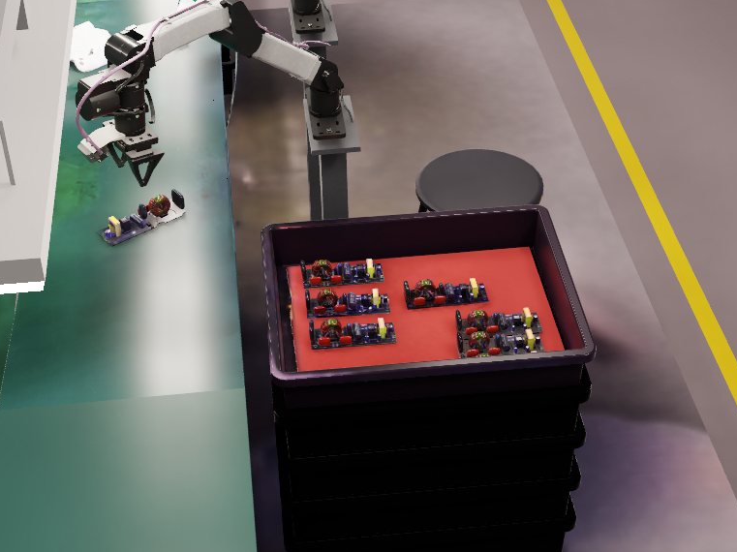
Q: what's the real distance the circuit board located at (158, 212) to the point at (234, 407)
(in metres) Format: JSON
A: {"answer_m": 0.56}
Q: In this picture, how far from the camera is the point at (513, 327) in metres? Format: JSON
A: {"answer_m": 2.82}
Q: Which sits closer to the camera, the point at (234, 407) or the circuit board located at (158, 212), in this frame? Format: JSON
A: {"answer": "point at (234, 407)"}
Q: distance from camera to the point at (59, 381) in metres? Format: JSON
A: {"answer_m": 2.40}
